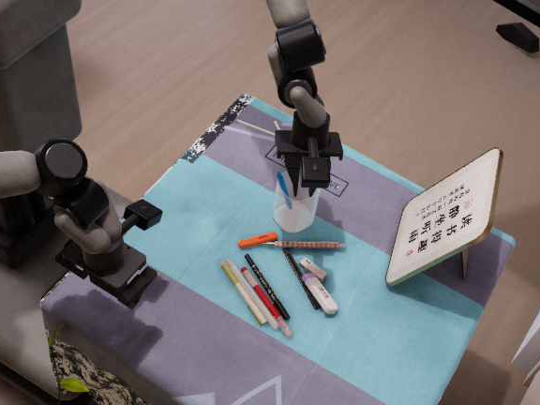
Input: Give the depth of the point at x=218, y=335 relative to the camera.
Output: 1.19 m
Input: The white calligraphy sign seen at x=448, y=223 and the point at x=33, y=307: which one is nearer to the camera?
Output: the white calligraphy sign seen at x=448, y=223
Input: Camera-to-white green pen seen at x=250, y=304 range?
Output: 1.21 m
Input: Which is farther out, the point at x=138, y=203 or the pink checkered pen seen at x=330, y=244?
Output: the pink checkered pen seen at x=330, y=244
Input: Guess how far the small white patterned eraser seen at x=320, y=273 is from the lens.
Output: 1.26 m
